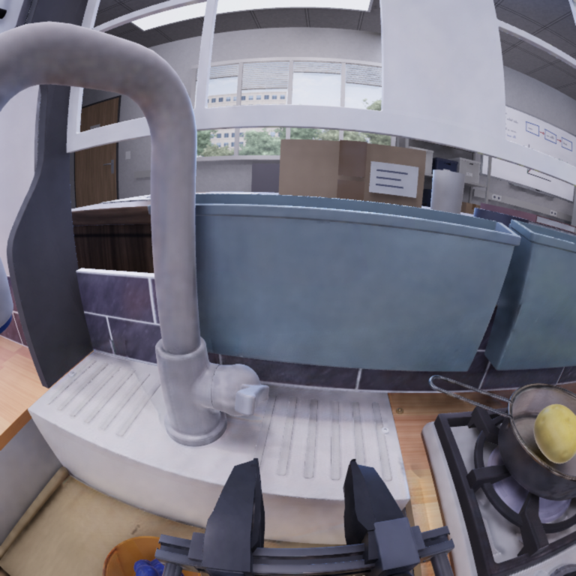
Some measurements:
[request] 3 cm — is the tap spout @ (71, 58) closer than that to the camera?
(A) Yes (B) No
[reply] (B) No
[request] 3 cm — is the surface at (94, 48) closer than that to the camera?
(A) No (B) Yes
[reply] (A) No
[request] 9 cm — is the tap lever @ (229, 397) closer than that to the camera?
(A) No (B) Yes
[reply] (A) No
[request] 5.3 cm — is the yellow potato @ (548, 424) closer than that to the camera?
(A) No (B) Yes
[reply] (A) No
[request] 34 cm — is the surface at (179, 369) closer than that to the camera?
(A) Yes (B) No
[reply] (A) Yes
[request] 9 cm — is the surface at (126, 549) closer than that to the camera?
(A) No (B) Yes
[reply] (A) No
